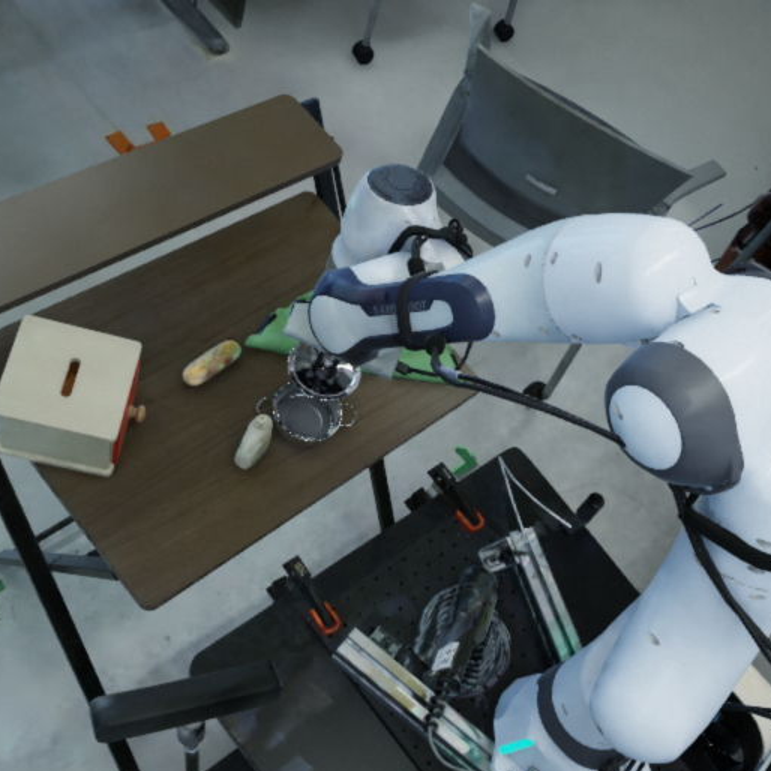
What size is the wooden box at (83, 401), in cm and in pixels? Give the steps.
Real size ≈ 18.1 cm
Opposite edges: (0, 381), (145, 416)
Size in pixels = sqrt((145 - 0)^2 + (416 - 381)^2) = 149 px
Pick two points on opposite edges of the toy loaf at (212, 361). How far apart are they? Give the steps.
Real size ≈ 9.7 cm
Opposite edges: (184, 381), (238, 345)
Size in pixels = sqrt((238 - 184)^2 + (381 - 345)^2) = 65 px
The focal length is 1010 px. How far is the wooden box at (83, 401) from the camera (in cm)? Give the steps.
Depth = focal length * real size / size in pixels = 1010 * 18.1 / 149 = 122.7 cm
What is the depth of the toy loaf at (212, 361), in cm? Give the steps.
Depth = focal length * real size / size in pixels = 1010 * 9.7 / 65 = 150.7 cm
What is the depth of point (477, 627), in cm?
132.0
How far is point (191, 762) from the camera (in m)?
1.018
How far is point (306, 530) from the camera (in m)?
2.160
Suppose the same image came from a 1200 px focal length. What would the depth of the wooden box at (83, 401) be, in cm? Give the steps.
Depth = focal length * real size / size in pixels = 1200 * 18.1 / 149 = 145.8 cm
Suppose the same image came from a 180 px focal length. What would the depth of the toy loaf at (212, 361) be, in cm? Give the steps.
Depth = focal length * real size / size in pixels = 180 * 9.7 / 65 = 26.9 cm
